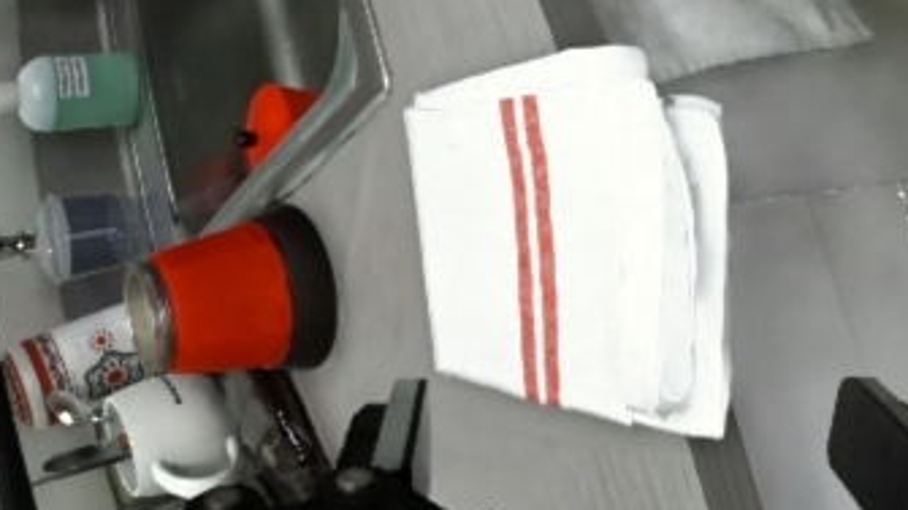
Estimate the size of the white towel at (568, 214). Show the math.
Actual size ≈ 15.7 cm
Edges: (562, 51), (577, 409)
Apparent size = √((577 − 562)² + (409 − 51)²) = 358 px
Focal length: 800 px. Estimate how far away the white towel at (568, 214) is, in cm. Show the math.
Distance = focal length × actual size / apparent size = 800 × 15.7 / 358 = 35.1 cm
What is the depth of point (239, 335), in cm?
47.6
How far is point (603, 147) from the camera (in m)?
0.317
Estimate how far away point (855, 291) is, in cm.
52.8
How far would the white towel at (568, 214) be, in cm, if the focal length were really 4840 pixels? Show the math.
Distance = focal length × actual size / apparent size = 4840 × 15.7 / 358 = 212.3 cm
